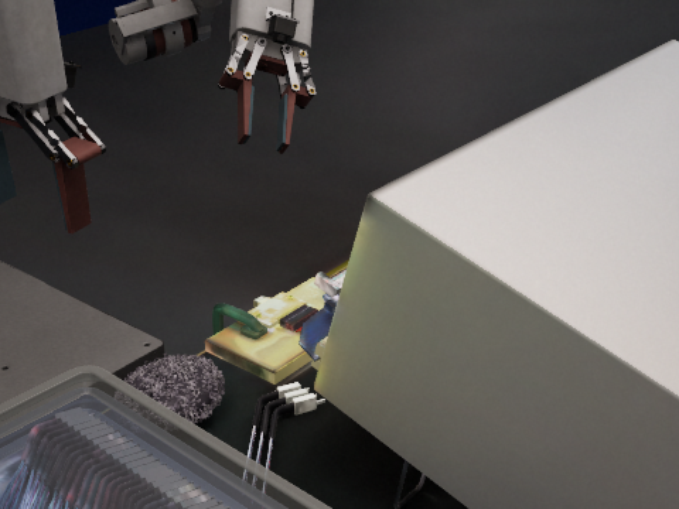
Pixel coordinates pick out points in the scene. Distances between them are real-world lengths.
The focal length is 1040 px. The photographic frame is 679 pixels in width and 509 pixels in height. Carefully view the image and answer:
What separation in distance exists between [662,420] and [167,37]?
1.113 meters

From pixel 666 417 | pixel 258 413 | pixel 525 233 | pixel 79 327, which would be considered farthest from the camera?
pixel 79 327

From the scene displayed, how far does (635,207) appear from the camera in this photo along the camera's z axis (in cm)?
61.8

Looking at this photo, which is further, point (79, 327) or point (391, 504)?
point (79, 327)

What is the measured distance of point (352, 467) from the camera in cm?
74.2

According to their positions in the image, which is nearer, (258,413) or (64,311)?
(258,413)

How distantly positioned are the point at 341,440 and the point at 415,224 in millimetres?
267

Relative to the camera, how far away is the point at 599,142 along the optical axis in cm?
67.6

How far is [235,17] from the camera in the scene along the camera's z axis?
3.627ft

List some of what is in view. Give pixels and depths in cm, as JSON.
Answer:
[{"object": "green clamp", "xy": [227, 310], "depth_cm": 88.5}, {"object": "black wire harness", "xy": [277, 403], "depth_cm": 79.6}]

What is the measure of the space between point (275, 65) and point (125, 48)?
16.63 inches

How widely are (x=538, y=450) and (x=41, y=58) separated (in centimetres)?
44.2

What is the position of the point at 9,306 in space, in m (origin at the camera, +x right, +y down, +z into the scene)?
(-0.509, 0.080, 1.625)

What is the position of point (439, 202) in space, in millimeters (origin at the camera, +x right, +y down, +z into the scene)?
(55, -29, 574)

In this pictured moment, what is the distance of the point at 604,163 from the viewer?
0.654m

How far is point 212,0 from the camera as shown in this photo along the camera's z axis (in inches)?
55.30

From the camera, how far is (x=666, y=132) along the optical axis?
710 mm

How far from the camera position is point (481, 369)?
55.9cm
